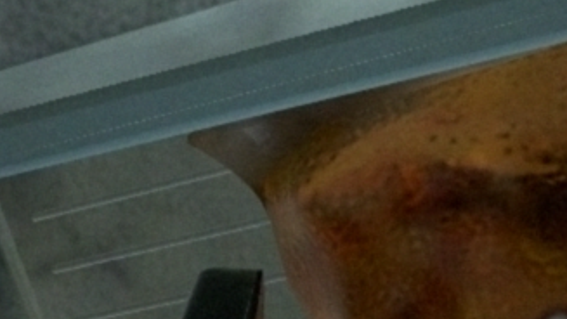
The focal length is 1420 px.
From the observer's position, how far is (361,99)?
6.41 inches

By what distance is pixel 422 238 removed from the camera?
0.494 feet

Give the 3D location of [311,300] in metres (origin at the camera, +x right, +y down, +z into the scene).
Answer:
(0.003, 0.017, 0.168)

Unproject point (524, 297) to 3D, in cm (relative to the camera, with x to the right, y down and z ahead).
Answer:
(2.5, 1.4, 14.5)

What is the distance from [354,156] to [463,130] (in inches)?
0.51

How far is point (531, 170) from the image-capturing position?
0.15m

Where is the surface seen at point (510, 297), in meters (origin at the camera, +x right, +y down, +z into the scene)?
(0.023, 0.014, 0.145)

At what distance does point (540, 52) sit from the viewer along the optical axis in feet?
0.51

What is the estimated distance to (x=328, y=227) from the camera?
0.15m

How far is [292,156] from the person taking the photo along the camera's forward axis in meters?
0.17

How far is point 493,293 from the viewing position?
5.70 inches

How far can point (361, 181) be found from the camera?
0.501ft

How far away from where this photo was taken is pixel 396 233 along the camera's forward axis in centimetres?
15.1
